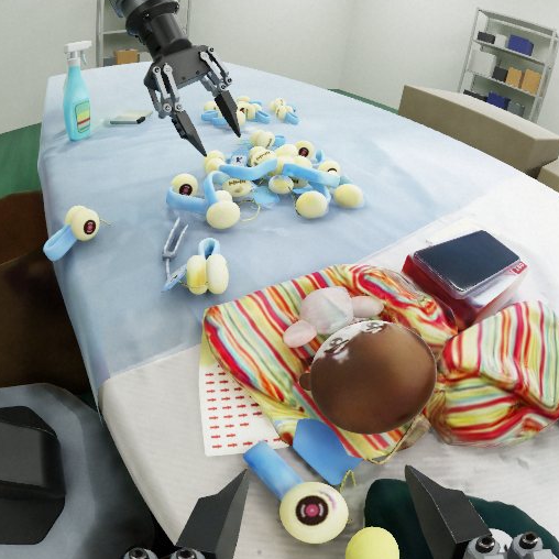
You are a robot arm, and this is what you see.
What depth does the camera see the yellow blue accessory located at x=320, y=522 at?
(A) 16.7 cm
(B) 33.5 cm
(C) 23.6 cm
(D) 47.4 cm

(A) 16.7 cm

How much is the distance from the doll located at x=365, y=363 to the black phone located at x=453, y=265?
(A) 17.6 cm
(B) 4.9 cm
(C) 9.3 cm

(A) 17.6 cm

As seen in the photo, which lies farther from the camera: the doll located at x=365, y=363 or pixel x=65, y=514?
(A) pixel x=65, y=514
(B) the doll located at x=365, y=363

(A) pixel x=65, y=514

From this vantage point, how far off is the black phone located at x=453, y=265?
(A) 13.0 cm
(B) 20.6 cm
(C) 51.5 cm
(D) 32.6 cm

(D) 32.6 cm

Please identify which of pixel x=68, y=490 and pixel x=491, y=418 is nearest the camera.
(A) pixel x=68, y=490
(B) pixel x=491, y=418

(B) pixel x=491, y=418

